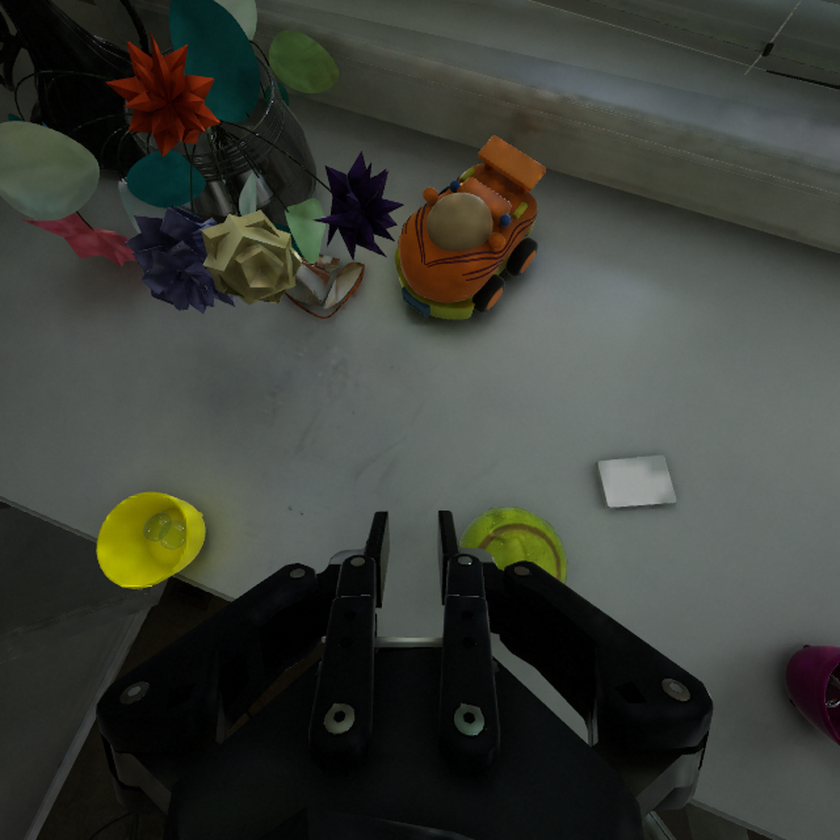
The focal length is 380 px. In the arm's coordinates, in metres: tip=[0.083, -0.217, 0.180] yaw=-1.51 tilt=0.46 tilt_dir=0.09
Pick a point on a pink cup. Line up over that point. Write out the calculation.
Pink cup: pixel (813, 673)
Spot straight below the gripper: (418, 522)
Offset right in the picture ≈ 0.232 m
Offset up in the picture ≈ -0.085 m
Picture right, in the arm's axes = (cos(yaw), sin(yaw)) = (cos(-1.51), sin(-1.51)) = (0.061, -0.998)
Picture up, in the arm's axes = (-sin(yaw), cos(yaw)) = (0.998, 0.061)
Move = offset right × picture right + offset up × picture up = 0.232 × (0.061, -0.998) + (-0.085) × (0.998, 0.061) = (-0.071, -0.237) m
New position = tip + move = (0.083, -0.217) + (-0.071, -0.237) = (0.012, -0.454) m
Distance to move = √((-0.071)² + (-0.237)²) = 0.247 m
Lined up already (within 0.02 m)? 0.247 ≥ 0.02, so no
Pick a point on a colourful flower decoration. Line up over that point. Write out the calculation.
Colourful flower decoration: pixel (239, 135)
Spot straight below the gripper: (418, 522)
Offset right in the picture ≈ -0.153 m
Offset up in the picture ≈ 0.322 m
Picture right, in the arm's axes = (cos(yaw), sin(yaw)) = (cos(-1.51), sin(-1.51)) = (0.061, -0.998)
Picture up, in the arm's axes = (-sin(yaw), cos(yaw)) = (0.998, 0.061)
Move = offset right × picture right + offset up × picture up = -0.153 × (0.061, -0.998) + 0.322 × (0.998, 0.061) = (0.312, 0.172) m
New position = tip + move = (0.083, -0.217) + (0.312, 0.172) = (0.395, -0.045) m
Distance to move = √(0.312² + 0.172²) = 0.356 m
Lined up already (within 0.02 m)? 0.356 ≥ 0.02, so no
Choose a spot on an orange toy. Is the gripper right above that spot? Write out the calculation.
Orange toy: pixel (473, 251)
Spot straight below the gripper: (418, 522)
Offset right in the picture ≈ 0.039 m
Offset up in the picture ≈ 0.179 m
Picture right, in the arm's axes = (cos(yaw), sin(yaw)) = (cos(-1.51), sin(-1.51)) = (0.061, -0.998)
Picture up, in the arm's axes = (-sin(yaw), cos(yaw)) = (0.998, 0.061)
Move = offset right × picture right + offset up × picture up = 0.039 × (0.061, -0.998) + 0.179 × (0.998, 0.061) = (0.181, -0.028) m
New position = tip + move = (0.083, -0.217) + (0.181, -0.028) = (0.264, -0.245) m
Distance to move = √(0.181² + (-0.028)²) = 0.183 m
Lined up (within 0.02 m)? 0.183 ≥ 0.02, so no
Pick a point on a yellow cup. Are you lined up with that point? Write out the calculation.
Yellow cup: pixel (130, 558)
Spot straight below the gripper: (418, 522)
Offset right in the picture ≈ -0.192 m
Offset up in the picture ≈ -0.022 m
Picture right, in the arm's axes = (cos(yaw), sin(yaw)) = (cos(-1.51), sin(-1.51)) = (0.061, -0.998)
Picture up, in the arm's axes = (-sin(yaw), cos(yaw)) = (0.998, 0.061)
Move = offset right × picture right + offset up × picture up = -0.192 × (0.061, -0.998) + (-0.022) × (0.998, 0.061) = (-0.034, 0.190) m
New position = tip + move = (0.083, -0.217) + (-0.034, 0.190) = (0.049, -0.027) m
Distance to move = √((-0.034)² + 0.190²) = 0.193 m
Lined up (within 0.02 m)? 0.193 ≥ 0.02, so no
